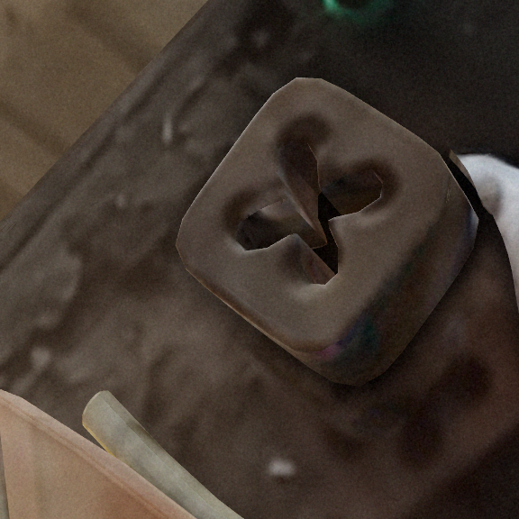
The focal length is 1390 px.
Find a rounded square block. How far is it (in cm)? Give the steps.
Pixel: (276, 181)
Opposite edges: (227, 153), (436, 305)
Apparent size = sqrt((436 - 227)**2 + (305 - 153)**2) = 258 px
Real size ~ 5.0 cm
Distance = focal length * real size / apparent size = 1390 * 5.0 / 258 = 26.9 cm
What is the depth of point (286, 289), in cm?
25.7
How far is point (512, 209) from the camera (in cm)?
25.4
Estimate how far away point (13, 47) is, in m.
0.90
